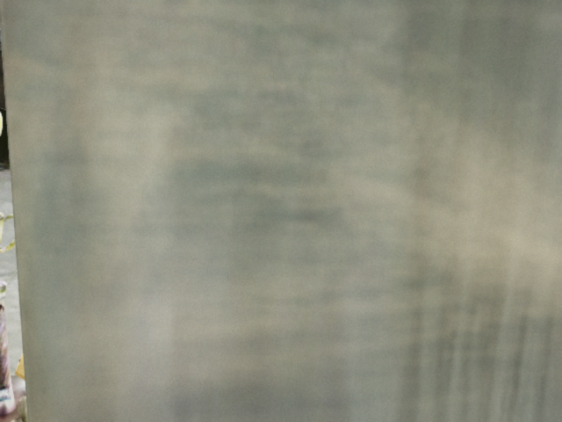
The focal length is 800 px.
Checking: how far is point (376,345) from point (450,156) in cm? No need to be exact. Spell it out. Eleven centimetres
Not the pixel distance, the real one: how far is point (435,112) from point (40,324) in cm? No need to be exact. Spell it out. Twenty-one centimetres
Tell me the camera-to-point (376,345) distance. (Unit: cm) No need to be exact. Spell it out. Forty-two centimetres
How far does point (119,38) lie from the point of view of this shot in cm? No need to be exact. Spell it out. Thirty-four centimetres
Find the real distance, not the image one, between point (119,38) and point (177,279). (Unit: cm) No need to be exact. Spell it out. Twelve centimetres
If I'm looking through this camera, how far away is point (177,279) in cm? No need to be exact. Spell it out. Thirty-eight centimetres
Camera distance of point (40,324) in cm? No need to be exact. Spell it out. Thirty-seven centimetres
